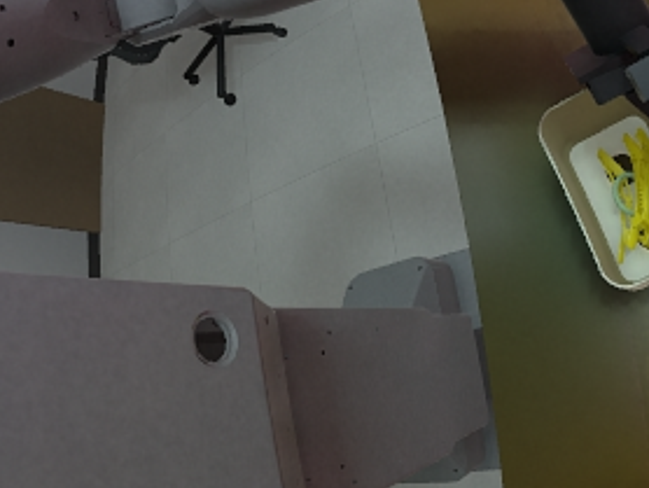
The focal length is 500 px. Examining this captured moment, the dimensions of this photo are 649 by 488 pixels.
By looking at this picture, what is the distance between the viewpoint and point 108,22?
46.6 centimetres

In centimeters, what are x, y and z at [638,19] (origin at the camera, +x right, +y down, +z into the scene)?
(21.1, -15.8, 26.8)

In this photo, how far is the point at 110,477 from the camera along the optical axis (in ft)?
0.634

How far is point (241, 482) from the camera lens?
0.809 feet

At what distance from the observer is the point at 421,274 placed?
38.78 inches

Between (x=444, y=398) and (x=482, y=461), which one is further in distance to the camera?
(x=482, y=461)

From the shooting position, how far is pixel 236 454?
0.823 ft

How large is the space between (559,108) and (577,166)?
0.087 metres

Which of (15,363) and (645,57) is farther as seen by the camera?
(645,57)

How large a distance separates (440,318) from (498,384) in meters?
0.124

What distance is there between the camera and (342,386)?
426mm

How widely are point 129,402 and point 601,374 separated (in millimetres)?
439

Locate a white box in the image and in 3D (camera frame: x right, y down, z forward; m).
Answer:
[568,136], at (0.239, -0.109, 0.440)

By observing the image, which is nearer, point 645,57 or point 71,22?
point 645,57

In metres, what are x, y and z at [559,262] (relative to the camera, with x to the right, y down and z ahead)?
(0.247, 0.019, 0.481)

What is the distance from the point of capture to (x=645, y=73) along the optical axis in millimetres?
228

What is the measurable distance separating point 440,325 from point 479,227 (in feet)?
0.450

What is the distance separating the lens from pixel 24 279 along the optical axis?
0.193 metres
